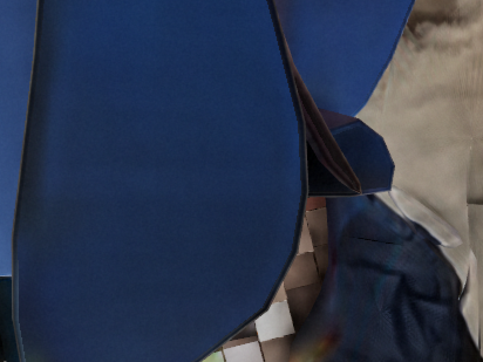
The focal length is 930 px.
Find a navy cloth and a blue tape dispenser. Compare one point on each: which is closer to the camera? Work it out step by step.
Navy cloth: pixel (376, 272), depth ≈ 54.7 cm
Blue tape dispenser: pixel (137, 186), depth ≈ 9.2 cm
Comparison: 9.2 < 54.7
Closer to the camera: blue tape dispenser
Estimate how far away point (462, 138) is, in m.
0.547
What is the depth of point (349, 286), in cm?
55.0
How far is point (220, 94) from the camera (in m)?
0.091
